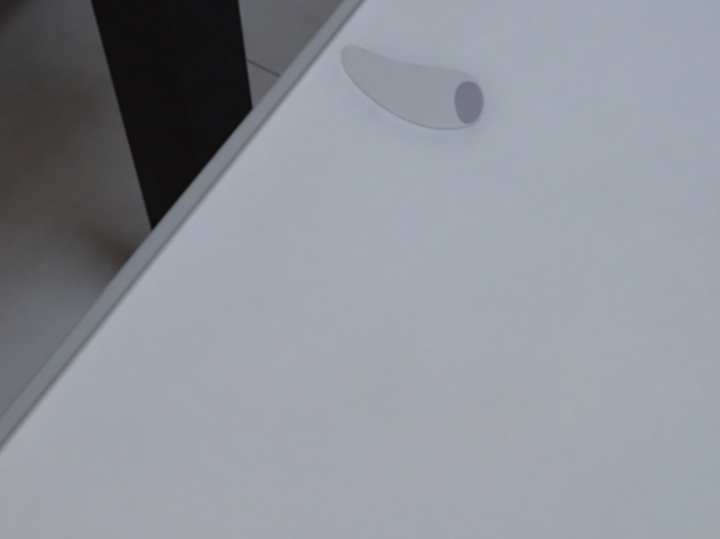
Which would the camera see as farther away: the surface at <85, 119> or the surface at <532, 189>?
the surface at <85, 119>
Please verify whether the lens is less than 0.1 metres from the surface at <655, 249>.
no
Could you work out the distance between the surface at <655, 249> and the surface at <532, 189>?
0.031 metres
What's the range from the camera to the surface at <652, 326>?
0.276 metres
